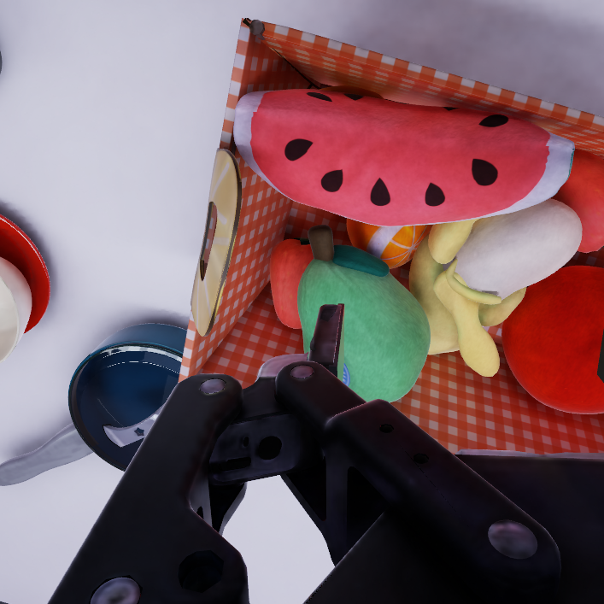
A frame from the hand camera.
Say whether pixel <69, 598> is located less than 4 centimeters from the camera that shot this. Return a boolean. False
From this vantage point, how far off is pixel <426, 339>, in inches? About 10.1 inches.
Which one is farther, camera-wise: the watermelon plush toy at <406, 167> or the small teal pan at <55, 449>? The small teal pan.
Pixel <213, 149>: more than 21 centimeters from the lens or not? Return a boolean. True
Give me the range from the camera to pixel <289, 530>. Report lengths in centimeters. About 45.1 centimeters.
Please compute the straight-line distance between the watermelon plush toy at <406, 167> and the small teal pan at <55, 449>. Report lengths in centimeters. About 33.5 centimeters.
